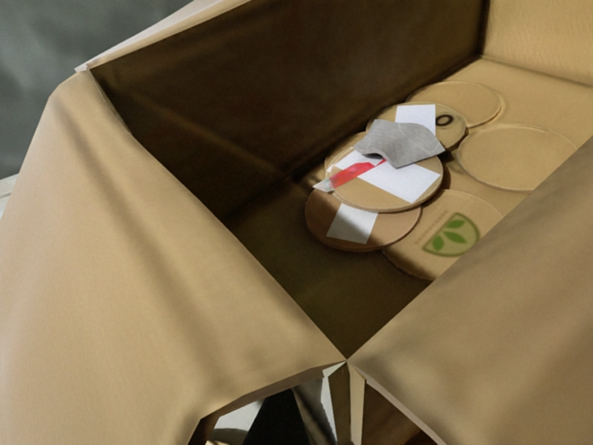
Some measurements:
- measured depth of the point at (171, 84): 5.8 inches
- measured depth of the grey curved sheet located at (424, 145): 7.6 inches
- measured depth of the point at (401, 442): 4.2 inches
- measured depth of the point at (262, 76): 6.9 inches
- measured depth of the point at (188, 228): 2.4 inches
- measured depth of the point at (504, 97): 9.2 inches
